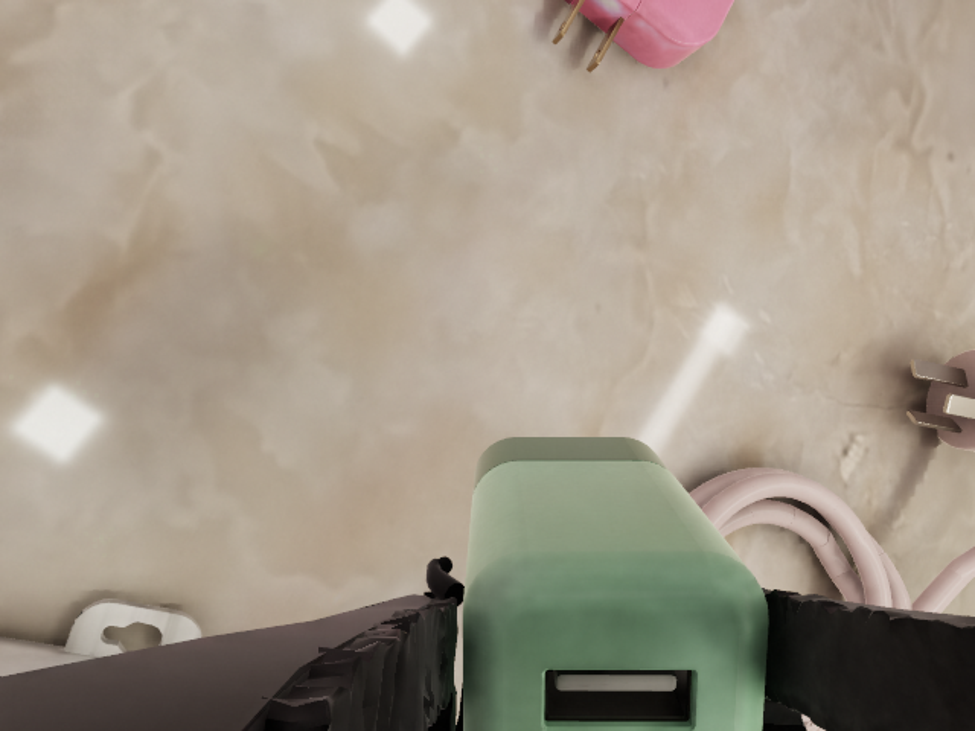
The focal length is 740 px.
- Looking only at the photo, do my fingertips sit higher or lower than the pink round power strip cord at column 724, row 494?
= lower
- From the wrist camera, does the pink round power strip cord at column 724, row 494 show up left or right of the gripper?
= right
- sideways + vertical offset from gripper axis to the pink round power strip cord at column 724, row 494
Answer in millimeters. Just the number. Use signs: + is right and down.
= 57, 22
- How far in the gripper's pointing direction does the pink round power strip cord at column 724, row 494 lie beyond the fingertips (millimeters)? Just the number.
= 125
